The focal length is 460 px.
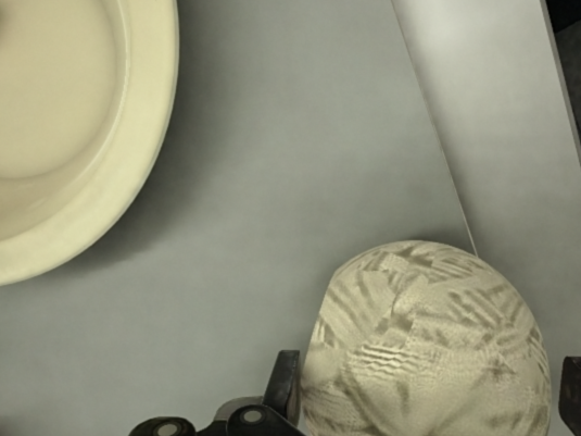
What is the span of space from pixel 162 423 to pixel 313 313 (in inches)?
3.57

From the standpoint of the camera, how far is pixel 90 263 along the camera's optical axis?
0.19 metres

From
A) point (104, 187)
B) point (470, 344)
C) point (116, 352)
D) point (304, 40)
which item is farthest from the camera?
point (116, 352)

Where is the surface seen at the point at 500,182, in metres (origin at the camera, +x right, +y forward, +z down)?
(0.083, 0.178, -0.014)

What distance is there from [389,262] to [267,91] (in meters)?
0.08

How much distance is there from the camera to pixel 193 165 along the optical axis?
183 mm

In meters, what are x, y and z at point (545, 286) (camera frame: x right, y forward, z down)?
(0.105, 0.182, 0.028)

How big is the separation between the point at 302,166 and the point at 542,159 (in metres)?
0.09

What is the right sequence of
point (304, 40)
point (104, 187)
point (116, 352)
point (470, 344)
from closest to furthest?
point (470, 344), point (104, 187), point (304, 40), point (116, 352)

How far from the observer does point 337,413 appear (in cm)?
12.6

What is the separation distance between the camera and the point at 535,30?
17.0 cm

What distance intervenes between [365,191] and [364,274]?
47 millimetres

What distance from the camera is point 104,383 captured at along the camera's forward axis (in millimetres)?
201

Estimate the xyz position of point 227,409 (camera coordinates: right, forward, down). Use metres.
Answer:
(-0.016, 0.120, 0.050)

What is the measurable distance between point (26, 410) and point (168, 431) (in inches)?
5.62

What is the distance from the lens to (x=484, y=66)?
0.17 metres

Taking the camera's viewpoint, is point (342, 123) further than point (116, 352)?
No

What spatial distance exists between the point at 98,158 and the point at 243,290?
0.07m

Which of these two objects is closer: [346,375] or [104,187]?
[346,375]

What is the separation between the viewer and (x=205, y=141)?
0.594 ft

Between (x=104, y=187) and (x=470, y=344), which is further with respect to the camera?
(x=104, y=187)

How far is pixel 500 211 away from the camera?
0.589 ft

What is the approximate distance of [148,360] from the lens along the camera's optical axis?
0.647 feet
